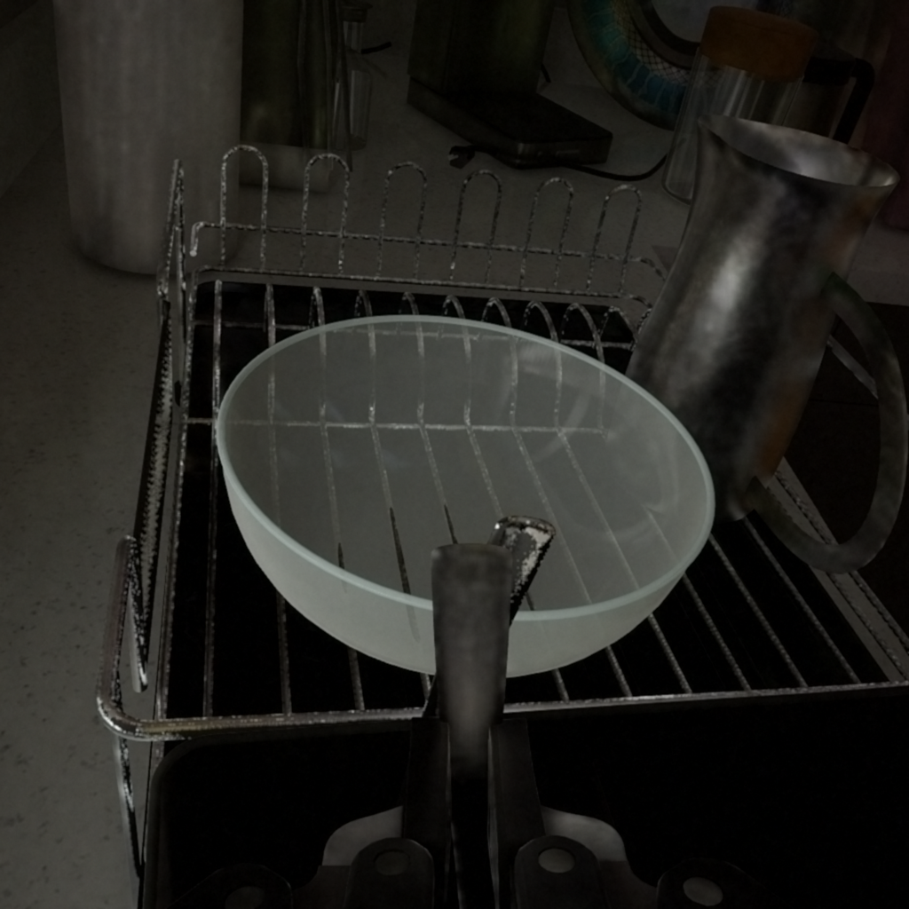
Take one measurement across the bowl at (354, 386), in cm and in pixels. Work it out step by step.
Actual size: about 17.9 cm
Opposite edges: (226, 487), (715, 504)
Size in pixels = sqrt((715 - 226)^2 + (504 - 487)^2) = 489 px
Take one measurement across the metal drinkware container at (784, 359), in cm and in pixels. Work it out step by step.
Actual size: about 17.0 cm
Opposite edges: (740, 518), (845, 144)
Size in pixels = sqrt((845 - 740)^2 + (518 - 144)^2) = 388 px
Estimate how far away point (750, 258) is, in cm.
35.2
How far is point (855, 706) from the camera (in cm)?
22.2
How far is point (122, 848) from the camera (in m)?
0.350
